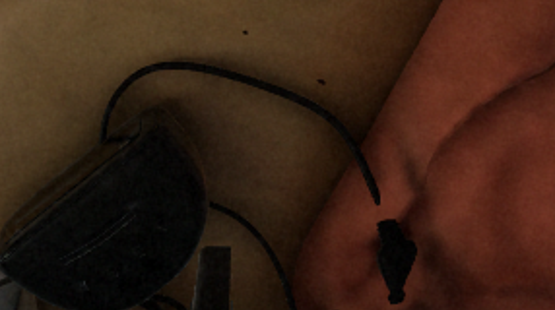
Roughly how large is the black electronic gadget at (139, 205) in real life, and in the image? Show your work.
Actual size ≈ 9.5 cm
Endpoints: (31, 293), (199, 158)
Size in pixels = √((199 − 31)² + (293 − 158)²) = 216 px
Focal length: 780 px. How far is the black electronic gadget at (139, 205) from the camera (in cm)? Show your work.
Distance = focal length × actual size / size in pixels = 780 × 9.5 / 216 = 34.3 cm
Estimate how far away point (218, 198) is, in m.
0.38
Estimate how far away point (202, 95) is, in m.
0.36
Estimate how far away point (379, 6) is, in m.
0.36
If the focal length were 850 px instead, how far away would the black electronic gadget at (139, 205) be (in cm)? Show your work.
Distance = focal length × actual size / size in pixels = 850 × 9.5 / 216 = 37.4 cm
